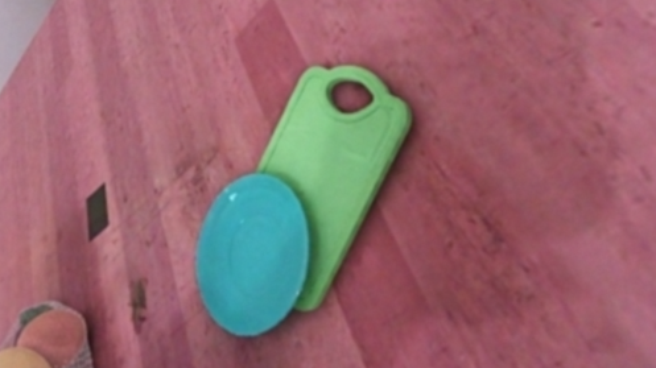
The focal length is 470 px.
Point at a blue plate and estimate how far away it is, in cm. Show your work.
Location: (260, 261)
Opposite edges: (253, 174), (253, 335)
Size in the image = 335 - 174 = 161 px
True size: about 9.8 cm
Depth = focal length * true size / size in the image = 470 * 9.8 / 161 = 28.6 cm
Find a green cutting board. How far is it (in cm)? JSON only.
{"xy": [328, 149], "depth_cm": 28.0}
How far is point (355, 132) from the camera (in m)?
0.269
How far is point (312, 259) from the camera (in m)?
0.273
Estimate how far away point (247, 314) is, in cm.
29.0
